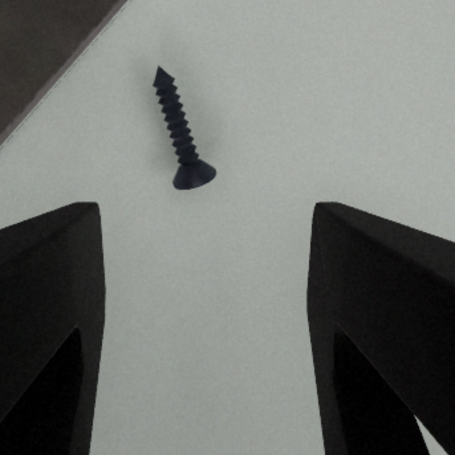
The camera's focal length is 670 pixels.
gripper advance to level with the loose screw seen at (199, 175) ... 2.6 centimetres.
